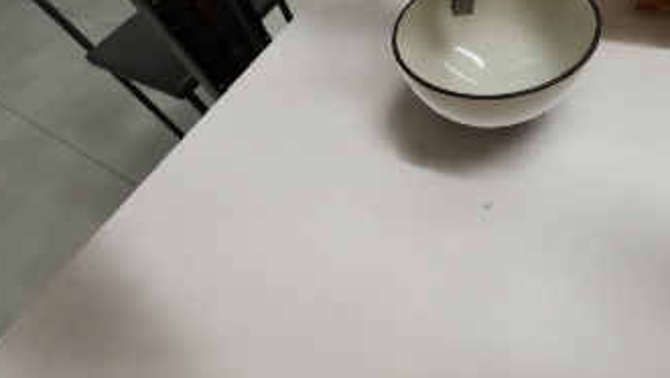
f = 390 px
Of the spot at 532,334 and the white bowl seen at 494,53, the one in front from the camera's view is the spot at 532,334.
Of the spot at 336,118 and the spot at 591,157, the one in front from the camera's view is the spot at 591,157.
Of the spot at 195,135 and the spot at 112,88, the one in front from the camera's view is the spot at 195,135.
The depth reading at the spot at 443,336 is 200 mm.
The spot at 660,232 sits 185 mm from the camera.
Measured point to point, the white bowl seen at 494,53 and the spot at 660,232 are 144 mm apart.
